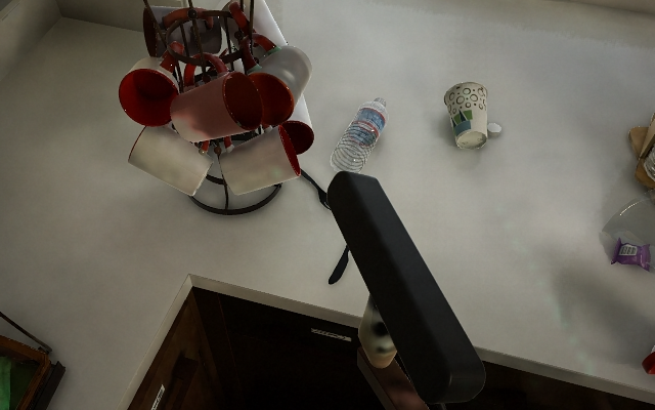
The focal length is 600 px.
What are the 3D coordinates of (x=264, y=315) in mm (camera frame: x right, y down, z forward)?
(-110, 192, 1042)

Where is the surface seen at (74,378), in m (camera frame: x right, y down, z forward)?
(-0.371, 0.254, 0.872)

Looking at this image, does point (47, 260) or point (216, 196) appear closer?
point (47, 260)

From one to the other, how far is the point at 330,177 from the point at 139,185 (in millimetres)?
354

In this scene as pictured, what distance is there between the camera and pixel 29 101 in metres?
1.240

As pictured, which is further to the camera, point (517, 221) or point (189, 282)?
point (517, 221)

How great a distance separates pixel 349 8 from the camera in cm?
147.7

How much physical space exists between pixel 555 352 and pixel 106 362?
679 mm

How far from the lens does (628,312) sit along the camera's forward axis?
96.2cm

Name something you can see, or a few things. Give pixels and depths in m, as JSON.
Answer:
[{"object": "clear plastic water bottle", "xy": [377, 117], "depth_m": 1.150}, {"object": "mug tree", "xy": [210, 119], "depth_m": 0.823}, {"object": "cup", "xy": [465, 95], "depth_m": 1.170}, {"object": "purple wrapper", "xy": [625, 257], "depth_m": 1.017}]

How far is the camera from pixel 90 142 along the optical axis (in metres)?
1.170

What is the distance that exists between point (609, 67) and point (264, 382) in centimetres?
104.5

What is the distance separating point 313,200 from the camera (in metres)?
1.092

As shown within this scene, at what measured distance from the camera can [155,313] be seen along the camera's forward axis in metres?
0.942

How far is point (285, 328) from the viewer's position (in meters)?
1.050

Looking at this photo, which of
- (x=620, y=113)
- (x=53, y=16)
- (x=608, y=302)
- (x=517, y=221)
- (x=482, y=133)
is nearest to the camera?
(x=608, y=302)

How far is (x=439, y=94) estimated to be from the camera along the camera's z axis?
1283 mm

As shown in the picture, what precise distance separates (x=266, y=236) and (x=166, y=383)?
0.958ft
